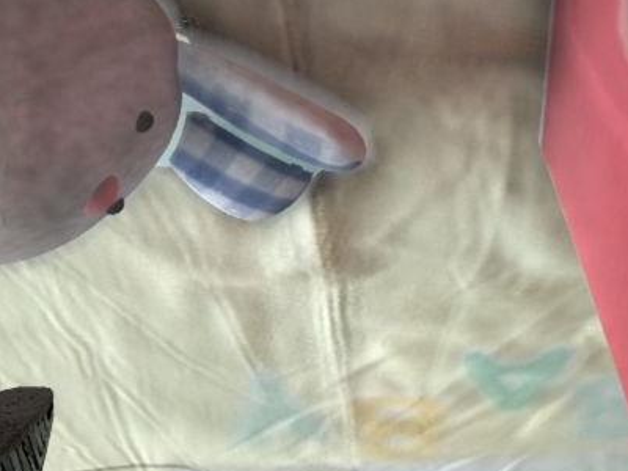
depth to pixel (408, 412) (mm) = 319
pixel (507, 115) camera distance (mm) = 232
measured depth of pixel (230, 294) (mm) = 276
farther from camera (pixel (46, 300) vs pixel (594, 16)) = pixel (46, 300)
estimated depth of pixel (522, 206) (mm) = 253
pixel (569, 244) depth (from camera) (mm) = 264
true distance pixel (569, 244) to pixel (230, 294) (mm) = 108
